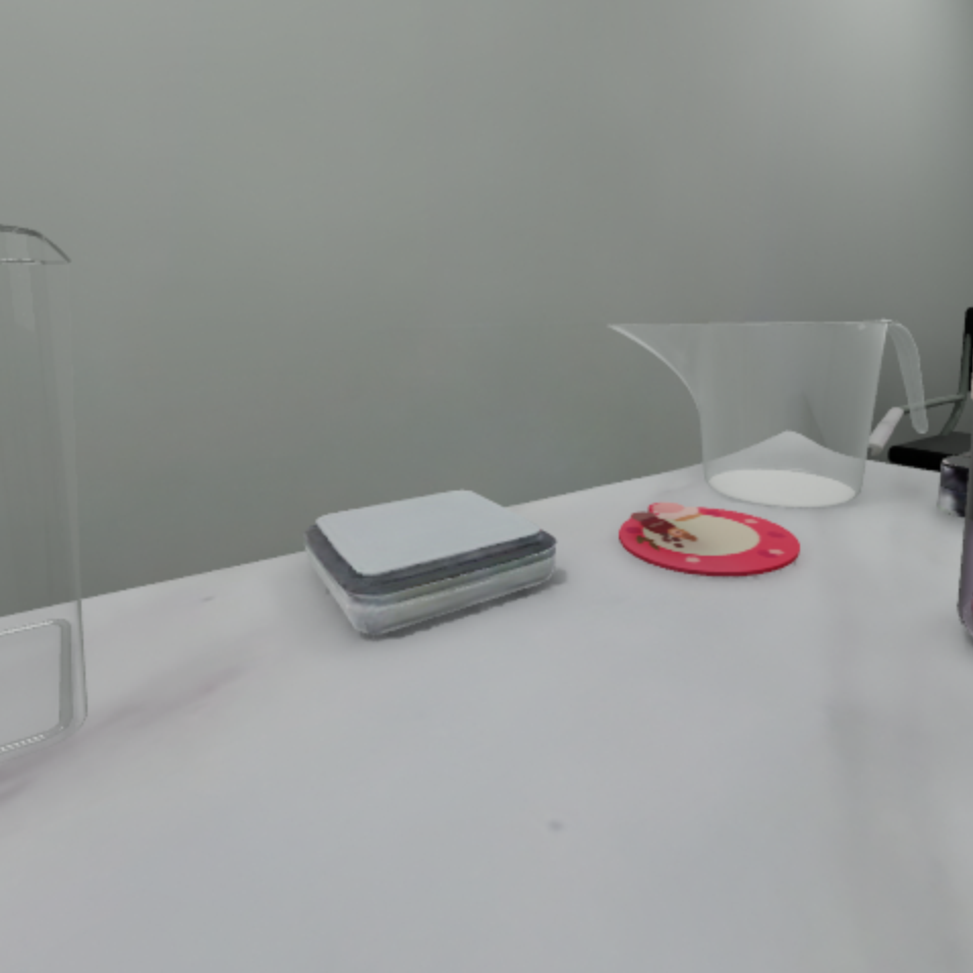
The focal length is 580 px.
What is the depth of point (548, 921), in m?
0.138
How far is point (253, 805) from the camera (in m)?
0.173
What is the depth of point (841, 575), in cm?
32.5
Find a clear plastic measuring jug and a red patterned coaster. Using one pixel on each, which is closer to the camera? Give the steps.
Clear plastic measuring jug: at (794, 442), depth ≈ 42.9 cm
Red patterned coaster: at (725, 540), depth ≈ 36.9 cm
Compare the depths: 36.9 < 42.9
Answer: red patterned coaster
